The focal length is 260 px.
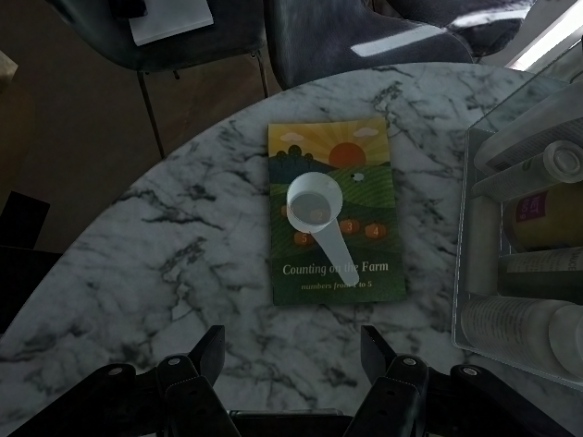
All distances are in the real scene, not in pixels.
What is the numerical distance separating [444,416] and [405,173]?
0.248 metres

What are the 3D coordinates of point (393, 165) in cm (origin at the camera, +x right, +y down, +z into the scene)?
(11.6, -6.0, 29.3)

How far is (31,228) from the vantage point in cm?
82.4

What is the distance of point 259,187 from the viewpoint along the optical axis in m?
0.274

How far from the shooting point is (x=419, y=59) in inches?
27.25

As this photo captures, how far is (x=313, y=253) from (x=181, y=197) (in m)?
0.144

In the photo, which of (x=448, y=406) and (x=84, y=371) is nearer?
(x=448, y=406)

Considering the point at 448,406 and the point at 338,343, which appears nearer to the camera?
the point at 448,406

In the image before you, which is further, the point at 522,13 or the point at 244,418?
the point at 522,13

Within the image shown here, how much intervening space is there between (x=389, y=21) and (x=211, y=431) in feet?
3.056

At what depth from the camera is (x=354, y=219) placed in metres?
0.261

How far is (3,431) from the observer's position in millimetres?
209

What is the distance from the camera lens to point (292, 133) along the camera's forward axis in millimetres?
282

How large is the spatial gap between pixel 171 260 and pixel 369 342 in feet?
0.650

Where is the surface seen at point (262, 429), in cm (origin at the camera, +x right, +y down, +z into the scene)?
(-0.8, 5.7, 7.0)

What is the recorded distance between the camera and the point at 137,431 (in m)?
0.089

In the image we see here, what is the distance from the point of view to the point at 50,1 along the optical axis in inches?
18.08
